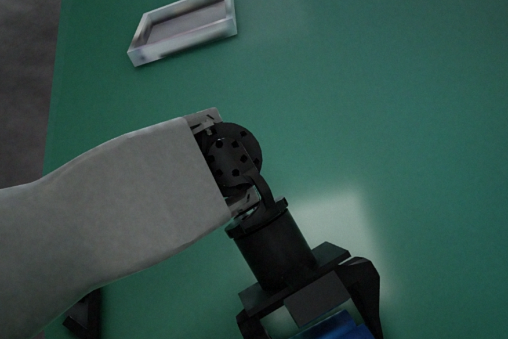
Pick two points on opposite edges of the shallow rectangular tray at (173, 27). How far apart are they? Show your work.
Actual span ≈ 17.6 cm
Edges: (131, 41), (234, 8)
Span in the image = √((234 − 131)² + (41 − 8)²) = 108 px
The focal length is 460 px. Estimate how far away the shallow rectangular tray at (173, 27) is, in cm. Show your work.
Depth = focal length × actual span / span in the image = 460 × 17.6 / 108 = 75.0 cm
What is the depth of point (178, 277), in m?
0.547
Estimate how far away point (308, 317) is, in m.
0.324
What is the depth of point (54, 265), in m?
0.275
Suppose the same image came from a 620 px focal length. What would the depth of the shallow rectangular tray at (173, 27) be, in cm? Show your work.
Depth = focal length × actual span / span in the image = 620 × 17.6 / 108 = 101.0 cm
